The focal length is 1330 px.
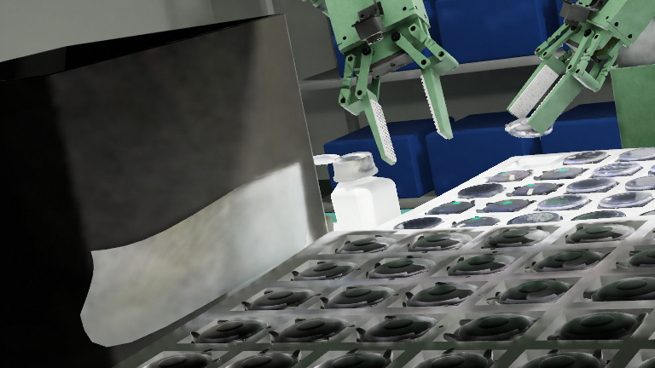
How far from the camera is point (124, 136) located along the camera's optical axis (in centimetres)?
106.4

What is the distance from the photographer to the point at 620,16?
1452mm

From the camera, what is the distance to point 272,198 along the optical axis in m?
1.20

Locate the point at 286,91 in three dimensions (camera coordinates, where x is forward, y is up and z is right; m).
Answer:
(1.218, 0.085, -0.038)

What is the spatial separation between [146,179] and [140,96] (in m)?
0.07

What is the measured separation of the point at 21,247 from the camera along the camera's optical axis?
108.1 cm

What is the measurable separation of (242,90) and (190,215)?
0.422ft

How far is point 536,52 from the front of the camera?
5.079 ft

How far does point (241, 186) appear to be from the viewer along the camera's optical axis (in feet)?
3.83

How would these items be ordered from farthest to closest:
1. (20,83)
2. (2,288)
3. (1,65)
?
(1,65) > (2,288) > (20,83)

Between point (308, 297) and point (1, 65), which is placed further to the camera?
point (1, 65)

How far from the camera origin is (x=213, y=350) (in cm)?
86.3

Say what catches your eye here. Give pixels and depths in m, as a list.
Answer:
- watch case (349, 296): 0.914 m

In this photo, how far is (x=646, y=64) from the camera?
5.800 feet

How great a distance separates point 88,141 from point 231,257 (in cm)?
18.4

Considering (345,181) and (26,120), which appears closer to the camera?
(26,120)

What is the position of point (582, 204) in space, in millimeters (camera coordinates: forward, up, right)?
(1286, -19, 246)

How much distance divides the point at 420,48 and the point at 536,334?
0.65 meters
